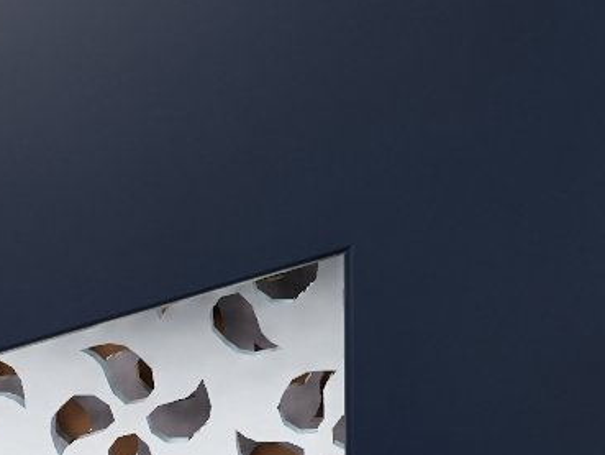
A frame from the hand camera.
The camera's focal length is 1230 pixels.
spatial distance the surface at (289,429) to the surface at (446,204): 0.068 m
the surface at (289,429)/the surface at (392,28) farther from lens: The surface at (289,429)
3D dist the surface at (230,138) to the surface at (256,378): 0.065 m
